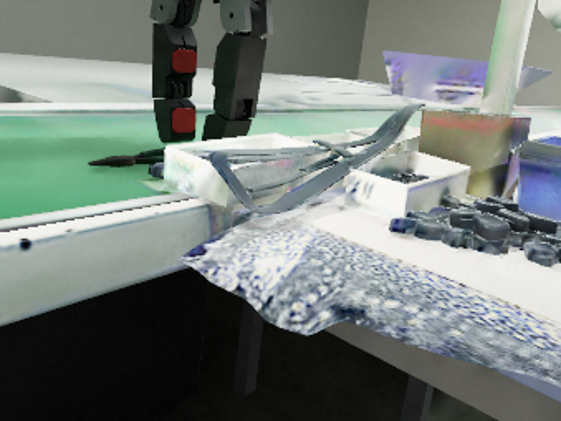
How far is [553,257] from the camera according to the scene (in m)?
0.388

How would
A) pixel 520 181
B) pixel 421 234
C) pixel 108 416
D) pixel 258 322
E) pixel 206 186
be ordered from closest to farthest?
pixel 421 234 → pixel 206 186 → pixel 520 181 → pixel 108 416 → pixel 258 322

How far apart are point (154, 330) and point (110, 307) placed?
0.146 m

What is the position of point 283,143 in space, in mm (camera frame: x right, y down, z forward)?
(4, -75, 571)

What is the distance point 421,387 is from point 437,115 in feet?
2.095

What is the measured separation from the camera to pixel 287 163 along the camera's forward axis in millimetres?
481

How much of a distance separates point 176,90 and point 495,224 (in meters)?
0.410

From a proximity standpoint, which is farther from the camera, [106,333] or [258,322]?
[258,322]

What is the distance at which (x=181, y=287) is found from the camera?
1.229 m

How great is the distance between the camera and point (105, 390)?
1153mm

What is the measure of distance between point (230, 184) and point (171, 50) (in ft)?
0.923

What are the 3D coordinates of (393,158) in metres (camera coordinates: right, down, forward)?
(0.124, -0.058, 0.560)

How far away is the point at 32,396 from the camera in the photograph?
1.028m

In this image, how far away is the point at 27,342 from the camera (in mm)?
986

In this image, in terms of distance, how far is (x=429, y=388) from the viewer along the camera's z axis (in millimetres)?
1026

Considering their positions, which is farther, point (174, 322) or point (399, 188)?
point (174, 322)

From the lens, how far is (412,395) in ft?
3.400
